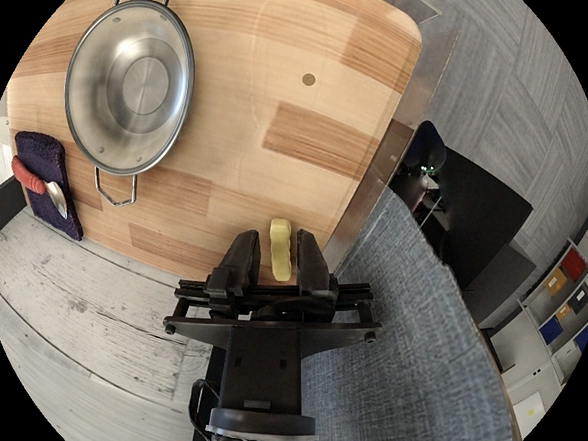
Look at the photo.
Does the yellow block at 279,264 appear closer to the camera than the surface at 407,74 in this picture? Return JSON.
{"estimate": false}
Estimate the camera's range to the surface at 326,11. (in centimeters) Return JSON.
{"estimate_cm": 7.6}
What's the depth of the spoon at 49,187 in this frame (centimeters)? Return JSON.
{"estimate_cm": 11.2}
